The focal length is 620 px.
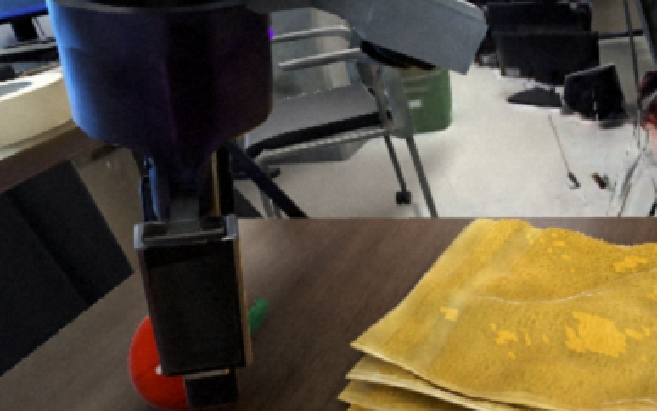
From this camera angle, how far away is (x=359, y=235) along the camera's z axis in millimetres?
470

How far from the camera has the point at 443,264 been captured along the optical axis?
1.188 ft

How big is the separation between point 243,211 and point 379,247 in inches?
6.60

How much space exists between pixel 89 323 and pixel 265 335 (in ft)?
0.454

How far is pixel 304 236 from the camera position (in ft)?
1.601

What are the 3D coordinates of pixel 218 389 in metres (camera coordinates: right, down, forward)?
(-0.047, 0.079, 0.269)

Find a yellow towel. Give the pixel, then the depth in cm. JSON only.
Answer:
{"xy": [493, 347], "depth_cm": 28.7}

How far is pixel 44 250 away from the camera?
1334 millimetres

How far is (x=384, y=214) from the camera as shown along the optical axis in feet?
7.414

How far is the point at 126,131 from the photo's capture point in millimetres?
221

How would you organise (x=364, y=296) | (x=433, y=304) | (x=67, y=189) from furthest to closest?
1. (x=67, y=189)
2. (x=364, y=296)
3. (x=433, y=304)

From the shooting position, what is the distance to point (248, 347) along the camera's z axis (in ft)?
0.751

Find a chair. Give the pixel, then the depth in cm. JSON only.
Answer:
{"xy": [265, 140], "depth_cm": 169.7}

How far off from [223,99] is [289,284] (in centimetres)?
22.1

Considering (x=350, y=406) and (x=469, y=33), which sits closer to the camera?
(x=469, y=33)

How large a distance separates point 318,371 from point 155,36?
7.66 inches

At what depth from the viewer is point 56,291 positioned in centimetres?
133.9

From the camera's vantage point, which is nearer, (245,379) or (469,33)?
(469,33)

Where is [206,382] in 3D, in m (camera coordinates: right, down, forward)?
(-0.051, 0.075, 0.266)
